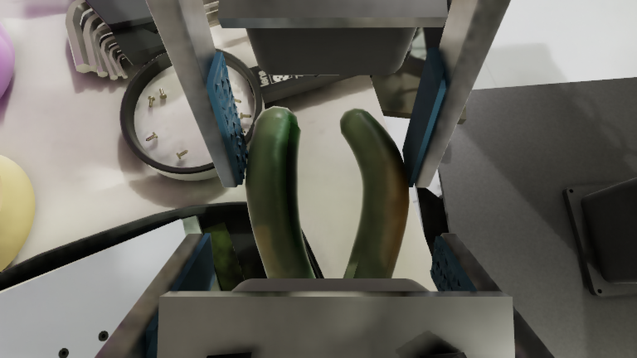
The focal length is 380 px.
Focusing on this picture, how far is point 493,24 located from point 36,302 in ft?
0.739

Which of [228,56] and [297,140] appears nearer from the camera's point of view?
[297,140]

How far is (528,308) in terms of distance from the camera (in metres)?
0.586

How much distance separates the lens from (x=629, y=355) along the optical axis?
1.861ft

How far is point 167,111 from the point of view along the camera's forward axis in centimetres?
23.4

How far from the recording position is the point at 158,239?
19.4cm

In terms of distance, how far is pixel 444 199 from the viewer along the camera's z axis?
64.0 cm

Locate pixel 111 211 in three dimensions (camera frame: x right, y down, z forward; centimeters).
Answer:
(-12.2, 1.9, 22.4)

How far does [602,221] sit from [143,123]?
646mm

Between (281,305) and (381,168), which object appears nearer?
(281,305)

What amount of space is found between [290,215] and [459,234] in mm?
533

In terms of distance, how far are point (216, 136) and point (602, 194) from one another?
0.642m

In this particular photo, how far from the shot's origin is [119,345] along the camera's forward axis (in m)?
0.089

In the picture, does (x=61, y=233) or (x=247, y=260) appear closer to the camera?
(x=247, y=260)

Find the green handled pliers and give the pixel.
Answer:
(269, 230)

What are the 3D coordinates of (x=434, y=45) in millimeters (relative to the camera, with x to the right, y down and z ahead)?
(198, -229, 652)

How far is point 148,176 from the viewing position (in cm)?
23.0

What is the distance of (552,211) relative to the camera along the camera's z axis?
24.77 inches
